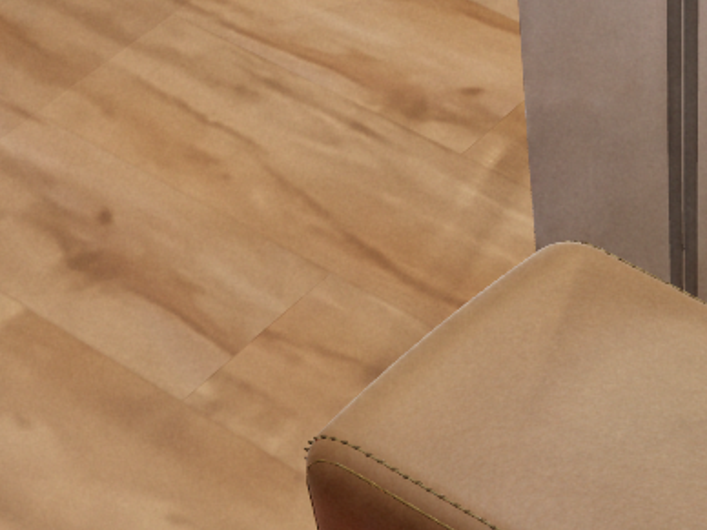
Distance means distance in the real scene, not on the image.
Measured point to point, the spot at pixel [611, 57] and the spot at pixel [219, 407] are 78 centimeters apart.
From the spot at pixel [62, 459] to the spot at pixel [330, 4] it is 50 centimeters.
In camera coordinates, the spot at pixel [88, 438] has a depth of 147 centimeters.
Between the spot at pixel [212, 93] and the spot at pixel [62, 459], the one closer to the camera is the spot at pixel [62, 459].
